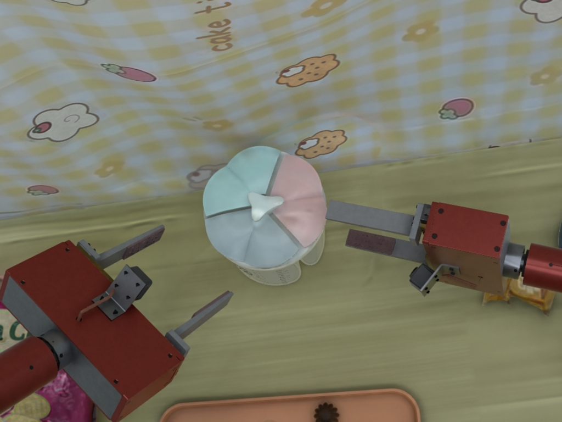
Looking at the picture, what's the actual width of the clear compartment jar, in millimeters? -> approximately 137 millimeters
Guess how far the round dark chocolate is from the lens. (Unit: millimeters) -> approximately 958 millimeters
